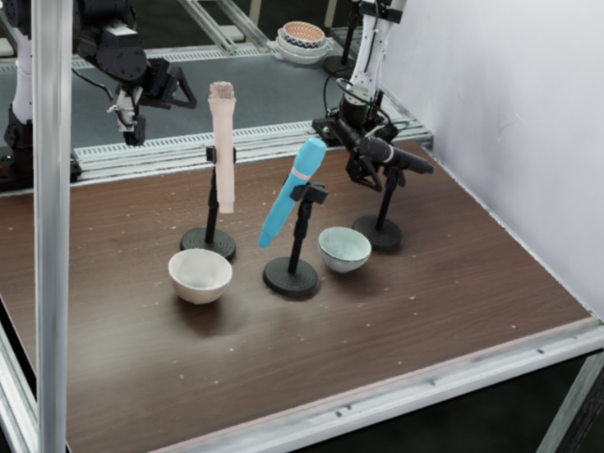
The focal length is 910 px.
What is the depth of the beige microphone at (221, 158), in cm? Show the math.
True size: about 23.5 cm
Endpoints: (221, 81), (221, 212)
Apparent size = 212 - 81 = 131 px
Distance from the camera = focal length * true size / apparent size = 910 * 23.5 / 131 = 163.2 cm
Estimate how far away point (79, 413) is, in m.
1.458
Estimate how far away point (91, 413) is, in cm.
146.3
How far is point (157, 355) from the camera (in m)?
1.588
